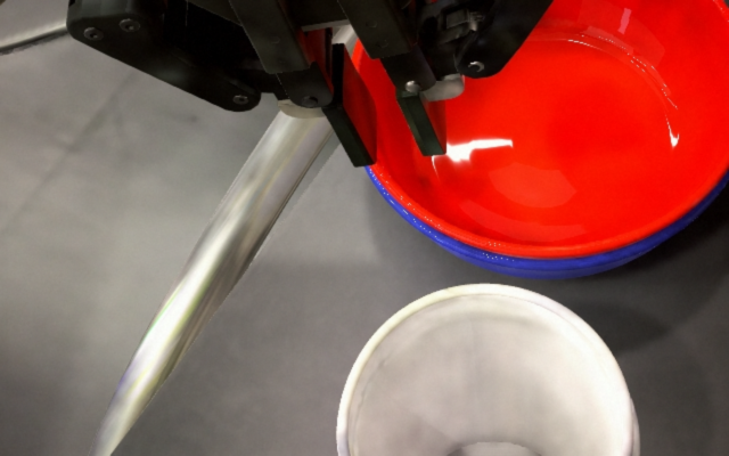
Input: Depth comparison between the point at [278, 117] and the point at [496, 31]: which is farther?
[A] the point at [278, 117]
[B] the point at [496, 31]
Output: [A] the point at [278, 117]
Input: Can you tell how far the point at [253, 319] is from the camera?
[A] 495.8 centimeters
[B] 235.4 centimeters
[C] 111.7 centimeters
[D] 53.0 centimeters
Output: [D] 53.0 centimeters
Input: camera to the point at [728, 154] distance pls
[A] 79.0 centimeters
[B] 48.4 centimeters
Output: [B] 48.4 centimeters
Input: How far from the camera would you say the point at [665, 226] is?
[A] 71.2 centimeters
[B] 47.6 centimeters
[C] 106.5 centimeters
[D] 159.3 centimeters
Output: [B] 47.6 centimeters
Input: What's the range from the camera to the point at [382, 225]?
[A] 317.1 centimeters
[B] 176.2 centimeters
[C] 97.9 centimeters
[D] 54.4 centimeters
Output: [D] 54.4 centimeters
